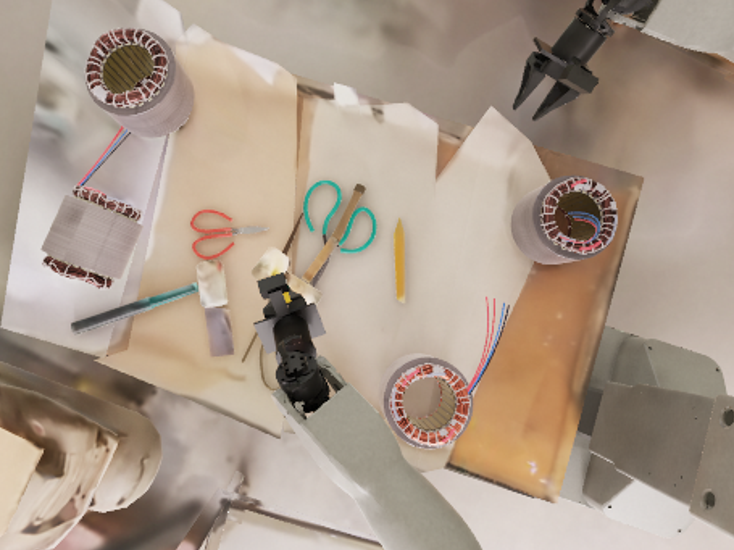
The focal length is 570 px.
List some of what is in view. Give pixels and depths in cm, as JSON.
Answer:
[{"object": "upright stator", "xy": [541, 202], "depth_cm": 99.2}, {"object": "grey motor stator", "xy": [455, 418], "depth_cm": 93.6}, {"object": "brown cardboard sheet", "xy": [202, 163], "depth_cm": 109.4}]

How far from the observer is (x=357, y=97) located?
112.7cm

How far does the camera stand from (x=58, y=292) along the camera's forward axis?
3.472 ft

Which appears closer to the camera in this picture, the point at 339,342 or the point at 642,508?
the point at 339,342

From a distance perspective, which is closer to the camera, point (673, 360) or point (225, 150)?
point (225, 150)

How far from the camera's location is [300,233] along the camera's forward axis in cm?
109.8

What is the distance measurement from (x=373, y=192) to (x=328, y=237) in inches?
4.95

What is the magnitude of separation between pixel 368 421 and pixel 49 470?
2.865 feet

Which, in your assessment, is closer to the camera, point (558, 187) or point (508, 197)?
point (558, 187)

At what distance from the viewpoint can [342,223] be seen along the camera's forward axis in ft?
3.55

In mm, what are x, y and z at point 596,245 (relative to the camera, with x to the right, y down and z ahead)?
(373, -50, 970)

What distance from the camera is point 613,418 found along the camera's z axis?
1.29m

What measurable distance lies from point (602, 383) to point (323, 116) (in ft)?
3.74

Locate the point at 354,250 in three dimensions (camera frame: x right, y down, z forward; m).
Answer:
(-0.027, -0.048, 1.091)

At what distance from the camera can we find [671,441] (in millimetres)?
1080

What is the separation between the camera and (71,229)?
92.8cm

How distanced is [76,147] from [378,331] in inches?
27.57

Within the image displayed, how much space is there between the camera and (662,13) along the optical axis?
0.80 meters
